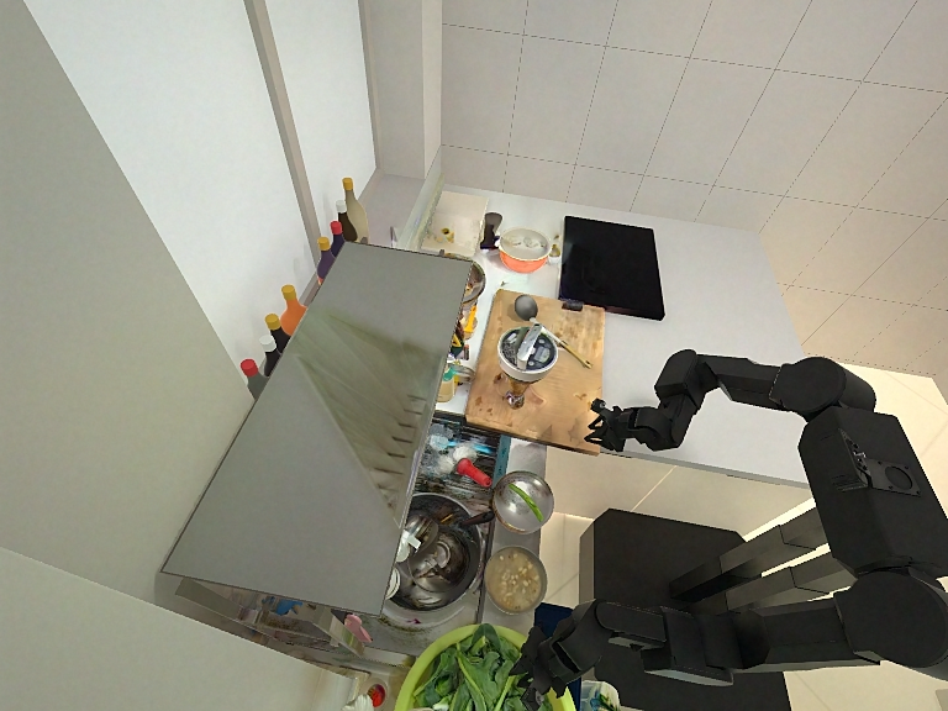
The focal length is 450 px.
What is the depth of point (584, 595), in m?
1.645
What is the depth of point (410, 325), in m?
0.908
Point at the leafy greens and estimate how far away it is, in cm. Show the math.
Position in the image: (479, 667)
Edges: (440, 656), (499, 699)
Span in the image = √((499 − 440)² + (699 − 656)²) = 73 px
True span ≈ 13.2 cm
Depth = focal length × true span ÷ span in the image = 450 × 13.2 ÷ 73 = 81.4 cm
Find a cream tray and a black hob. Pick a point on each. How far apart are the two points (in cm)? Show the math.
Cream tray: at (446, 232), depth ≈ 189.0 cm
Black hob: at (617, 262), depth ≈ 180.9 cm
Difference in the image plane ≈ 70.9 cm
Depth difference = 189.0 − 180.9 = 8.1 cm
Straight-line distance = √(difference in the image plane² + depth difference²) = √(70.9² + 8.1²) = 71.4 cm
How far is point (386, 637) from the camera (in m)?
1.170
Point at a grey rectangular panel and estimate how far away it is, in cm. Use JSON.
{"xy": [300, 500], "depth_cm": 67.7}
